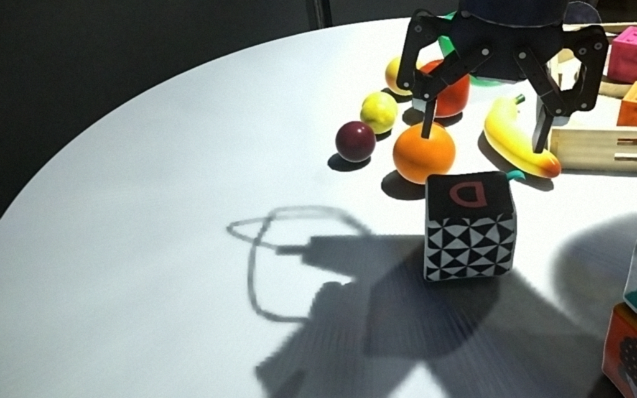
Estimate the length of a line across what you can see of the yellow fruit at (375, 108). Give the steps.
Physical size: about 5.2 cm
Edges: (365, 99), (394, 124)
Size in the image = sqrt((394 - 365)^2 + (124 - 99)^2) = 38 px
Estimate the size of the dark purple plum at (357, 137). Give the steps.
Physical size: about 5.1 cm
Edges: (340, 155), (370, 126)
Size in the image = sqrt((370 - 340)^2 + (155 - 126)^2) = 42 px
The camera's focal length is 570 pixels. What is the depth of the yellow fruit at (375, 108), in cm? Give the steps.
Distance from the camera = focal length * physical size / size in the image = 570 * 5.2 / 38 = 78.0 cm
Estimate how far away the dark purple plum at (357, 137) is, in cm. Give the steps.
Distance from the camera = focal length * physical size / size in the image = 570 * 5.1 / 42 = 69.2 cm
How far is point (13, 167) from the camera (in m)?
1.02
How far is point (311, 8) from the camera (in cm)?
161.6
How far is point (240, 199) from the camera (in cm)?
70.4
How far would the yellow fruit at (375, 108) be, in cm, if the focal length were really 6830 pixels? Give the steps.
Distance from the camera = focal length * physical size / size in the image = 6830 * 5.2 / 38 = 934.6 cm
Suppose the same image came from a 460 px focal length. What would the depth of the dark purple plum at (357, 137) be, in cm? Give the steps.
Distance from the camera = focal length * physical size / size in the image = 460 * 5.1 / 42 = 55.9 cm
